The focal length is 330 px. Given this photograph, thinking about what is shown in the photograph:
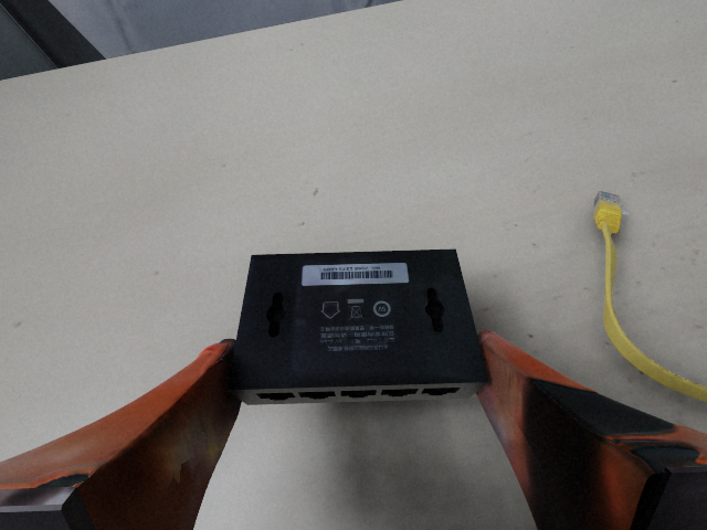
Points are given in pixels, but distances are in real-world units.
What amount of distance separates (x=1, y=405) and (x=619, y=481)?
25.7 centimetres

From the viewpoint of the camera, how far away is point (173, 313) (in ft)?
0.619

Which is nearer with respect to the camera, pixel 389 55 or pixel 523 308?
pixel 523 308

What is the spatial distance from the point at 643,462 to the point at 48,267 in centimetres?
29.4

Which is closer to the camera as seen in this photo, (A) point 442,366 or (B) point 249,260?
(A) point 442,366

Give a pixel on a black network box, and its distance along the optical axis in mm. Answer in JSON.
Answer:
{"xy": [309, 327], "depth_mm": 114}

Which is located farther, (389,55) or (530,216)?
(389,55)

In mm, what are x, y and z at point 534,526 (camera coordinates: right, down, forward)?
(70, 101, 128)

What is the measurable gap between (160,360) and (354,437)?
0.109 meters

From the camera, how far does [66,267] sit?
8.36 inches

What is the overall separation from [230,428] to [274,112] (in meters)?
0.247

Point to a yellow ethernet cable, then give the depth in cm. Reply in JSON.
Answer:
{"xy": [607, 202], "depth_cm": 18.2}

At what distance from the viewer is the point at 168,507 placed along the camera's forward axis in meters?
0.075

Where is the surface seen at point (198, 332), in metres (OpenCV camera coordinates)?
(-0.085, 0.037, 0.181)

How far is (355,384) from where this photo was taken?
0.339 feet

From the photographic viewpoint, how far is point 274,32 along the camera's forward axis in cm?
34.4

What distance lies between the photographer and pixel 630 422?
0.066 meters

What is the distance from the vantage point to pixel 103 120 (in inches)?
11.47

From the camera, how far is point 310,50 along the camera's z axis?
1.048ft
